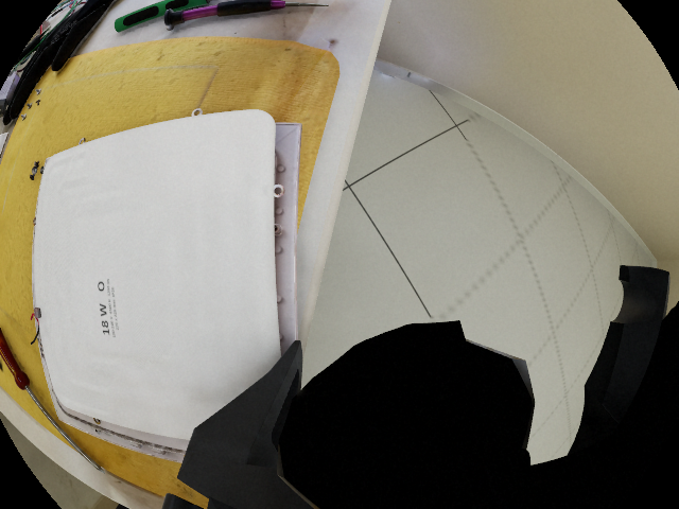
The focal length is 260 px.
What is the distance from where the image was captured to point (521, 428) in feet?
0.041

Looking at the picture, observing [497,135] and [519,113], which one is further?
[497,135]

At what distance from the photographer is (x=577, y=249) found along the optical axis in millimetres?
1103

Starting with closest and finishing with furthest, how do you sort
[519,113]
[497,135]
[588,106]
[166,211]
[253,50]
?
[166,211] → [253,50] → [588,106] → [519,113] → [497,135]

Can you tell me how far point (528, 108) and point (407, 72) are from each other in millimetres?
585

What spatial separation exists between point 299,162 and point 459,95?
46.77 inches

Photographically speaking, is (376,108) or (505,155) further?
(505,155)

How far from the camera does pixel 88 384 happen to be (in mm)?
97

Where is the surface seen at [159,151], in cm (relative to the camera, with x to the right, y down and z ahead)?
(-10.2, -5.9, 11.4)

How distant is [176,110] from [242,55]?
5.9 centimetres

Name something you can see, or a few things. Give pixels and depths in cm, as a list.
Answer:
- panel cover (195, 317): 11.4 cm
- purple precision screwdriver (245, 6): 12.5 cm

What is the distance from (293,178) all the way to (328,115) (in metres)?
0.047

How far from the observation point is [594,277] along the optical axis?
114.0cm

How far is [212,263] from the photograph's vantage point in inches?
4.61

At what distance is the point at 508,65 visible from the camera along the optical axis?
25.86 inches

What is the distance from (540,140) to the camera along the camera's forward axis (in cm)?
99.2

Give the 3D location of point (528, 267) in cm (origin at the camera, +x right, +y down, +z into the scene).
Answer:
(90.5, 6.3, 101.2)

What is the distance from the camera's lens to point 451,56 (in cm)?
73.6
